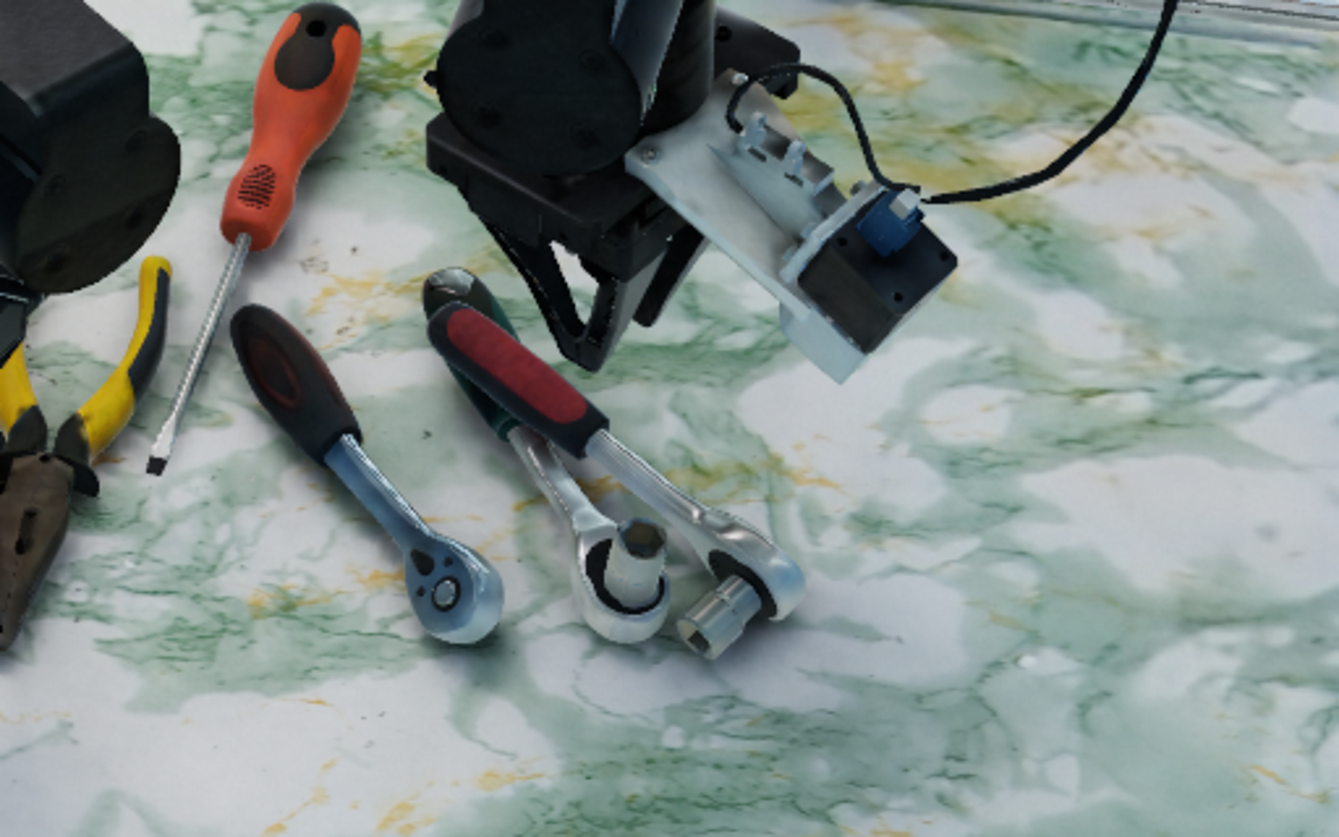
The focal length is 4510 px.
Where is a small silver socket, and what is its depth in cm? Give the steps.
Position in the image: (699, 626)
Opposite edges: (689, 645), (750, 584)
Size in pixels = sqrt((750 - 689)^2 + (645 - 584)^2) = 86 px
Physical size: about 2.7 cm
Distance = focal length * physical size / size in pixels = 4510 * 2.7 / 86 = 141.6 cm
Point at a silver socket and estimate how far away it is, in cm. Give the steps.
Position in the image: (639, 550)
Opposite edges: (624, 600), (648, 517)
Size in pixels = sqrt((648 - 624)^2 + (600 - 517)^2) = 86 px
Physical size: about 2.8 cm
Distance = focal length * physical size / size in pixels = 4510 * 2.8 / 86 = 146.8 cm
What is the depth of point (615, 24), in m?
1.180
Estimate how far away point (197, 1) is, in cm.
156.8
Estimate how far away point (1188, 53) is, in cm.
160.2
